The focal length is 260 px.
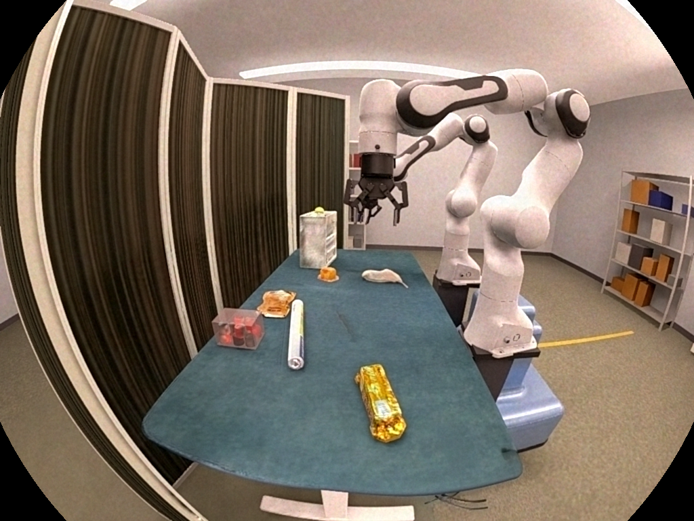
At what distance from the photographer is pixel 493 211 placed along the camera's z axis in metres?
0.558

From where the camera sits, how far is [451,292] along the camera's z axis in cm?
107.2

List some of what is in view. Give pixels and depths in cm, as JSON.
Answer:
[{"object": "clear box", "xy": [231, 320], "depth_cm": 62.4}, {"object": "pale cloth", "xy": [379, 278], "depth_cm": 110.4}, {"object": "gold packet", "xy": [381, 401], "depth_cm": 42.2}]

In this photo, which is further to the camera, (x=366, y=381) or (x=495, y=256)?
(x=495, y=256)

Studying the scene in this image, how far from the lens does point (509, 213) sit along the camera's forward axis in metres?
0.480

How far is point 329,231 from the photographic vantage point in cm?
129.4

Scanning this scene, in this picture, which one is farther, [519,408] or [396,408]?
[519,408]

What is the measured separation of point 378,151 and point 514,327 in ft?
1.772

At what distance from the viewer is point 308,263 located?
1.253 m

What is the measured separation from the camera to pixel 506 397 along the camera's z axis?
824 mm

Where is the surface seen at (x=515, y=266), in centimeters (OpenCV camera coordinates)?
(40.4, 1.4, 54.3)

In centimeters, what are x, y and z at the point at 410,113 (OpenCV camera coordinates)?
(11.6, -26.9, 42.3)

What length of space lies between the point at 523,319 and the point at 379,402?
0.445m

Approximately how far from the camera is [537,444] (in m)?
0.729

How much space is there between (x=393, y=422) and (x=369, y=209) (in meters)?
0.921

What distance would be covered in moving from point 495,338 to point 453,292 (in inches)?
20.14

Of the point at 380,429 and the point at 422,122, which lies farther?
the point at 422,122

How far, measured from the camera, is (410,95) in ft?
1.330
